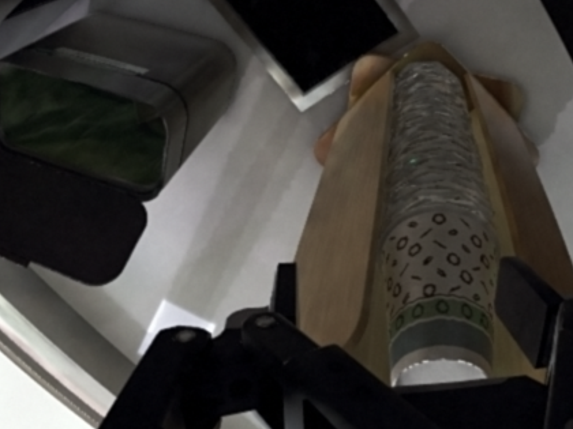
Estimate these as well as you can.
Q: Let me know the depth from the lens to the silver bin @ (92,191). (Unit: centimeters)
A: Its depth is about 52 cm.
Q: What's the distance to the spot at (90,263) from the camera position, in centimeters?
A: Maybe 48 cm.
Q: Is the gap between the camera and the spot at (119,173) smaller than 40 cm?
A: no
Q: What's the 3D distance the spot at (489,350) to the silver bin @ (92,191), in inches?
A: Around 17 in.
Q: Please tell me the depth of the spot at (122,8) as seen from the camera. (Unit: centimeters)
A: Depth: 64 cm.
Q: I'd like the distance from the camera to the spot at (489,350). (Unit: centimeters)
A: The depth is 25 cm.
